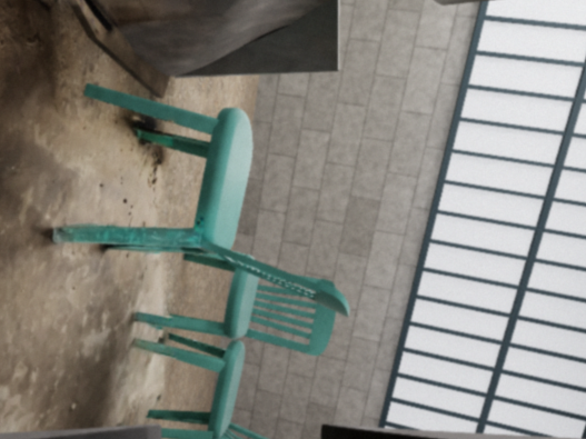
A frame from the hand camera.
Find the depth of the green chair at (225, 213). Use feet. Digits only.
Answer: 4.4
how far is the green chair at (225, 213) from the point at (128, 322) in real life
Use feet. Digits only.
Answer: 2.7
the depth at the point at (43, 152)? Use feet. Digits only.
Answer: 3.7
